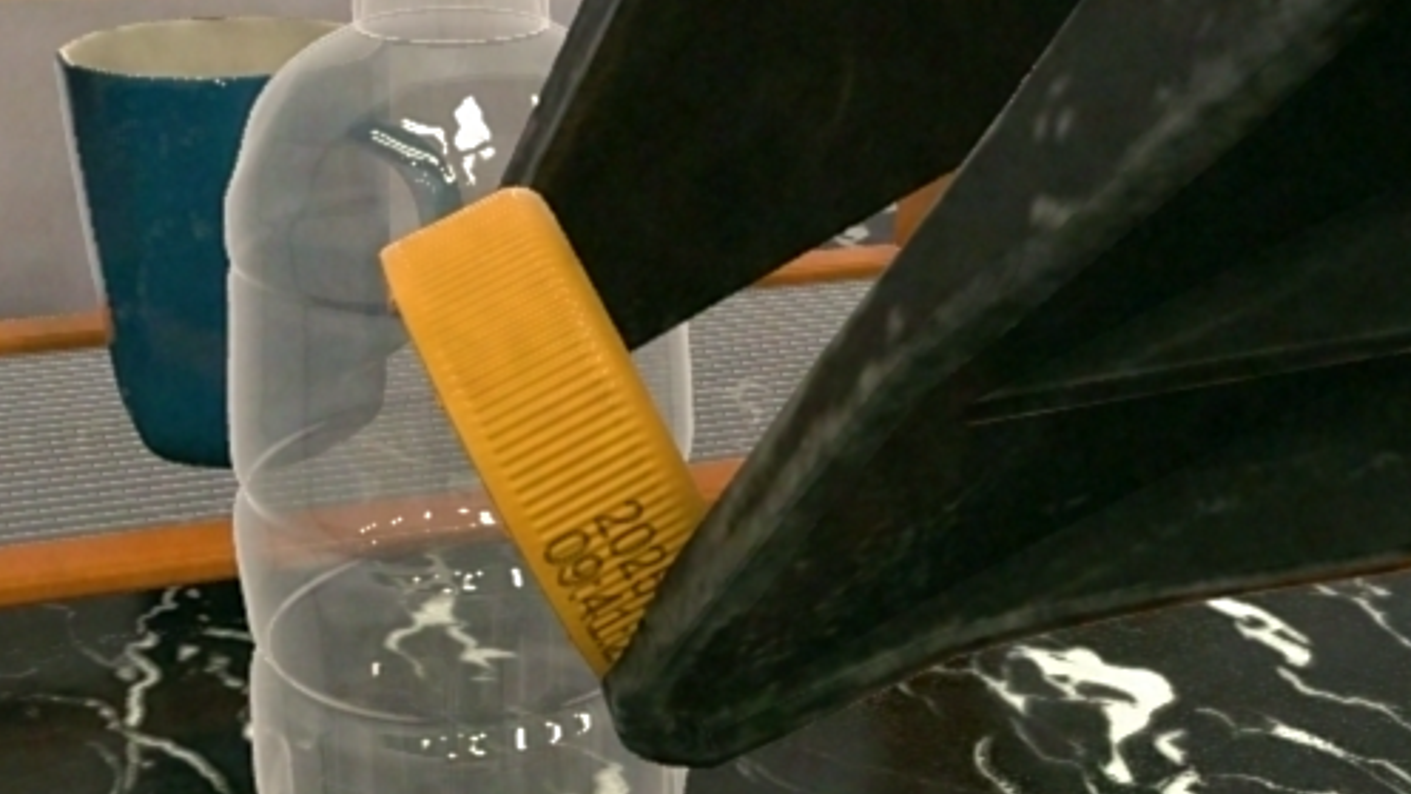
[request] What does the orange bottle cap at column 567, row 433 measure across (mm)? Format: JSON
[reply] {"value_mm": 13}
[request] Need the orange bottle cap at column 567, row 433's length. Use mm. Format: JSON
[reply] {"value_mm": 33}
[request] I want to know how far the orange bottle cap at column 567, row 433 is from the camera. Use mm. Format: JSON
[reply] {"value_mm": 125}
